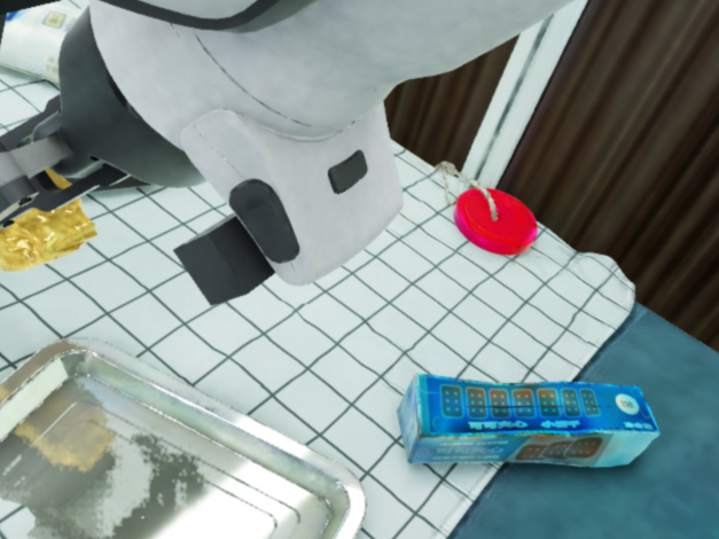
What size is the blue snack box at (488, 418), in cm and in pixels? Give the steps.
Physical size ≈ 20.6 cm
Edge pixels: (397, 417), (655, 422)
Size in pixels = √((655 - 397)² + (422 - 417)²) = 258 px
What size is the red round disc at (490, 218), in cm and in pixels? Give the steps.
Physical size ≈ 11.0 cm
Edge pixels: (444, 194), (533, 241)
Size in pixels = √((533 - 444)² + (241 - 194)²) = 101 px
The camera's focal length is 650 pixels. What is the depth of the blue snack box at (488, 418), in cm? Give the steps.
Depth = focal length × physical size / size in pixels = 650 × 20.6 / 258 = 51.9 cm
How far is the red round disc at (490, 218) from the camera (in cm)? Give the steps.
Depth = focal length × physical size / size in pixels = 650 × 11.0 / 101 = 70.8 cm
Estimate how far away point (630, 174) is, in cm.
71.8
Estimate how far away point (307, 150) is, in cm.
22.1
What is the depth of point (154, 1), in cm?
13.4
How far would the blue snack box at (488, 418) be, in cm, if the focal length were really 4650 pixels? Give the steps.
Depth = focal length × physical size / size in pixels = 4650 × 20.6 / 258 = 371.3 cm
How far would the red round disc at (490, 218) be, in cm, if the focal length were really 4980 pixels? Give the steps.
Depth = focal length × physical size / size in pixels = 4980 × 11.0 / 101 = 542.4 cm
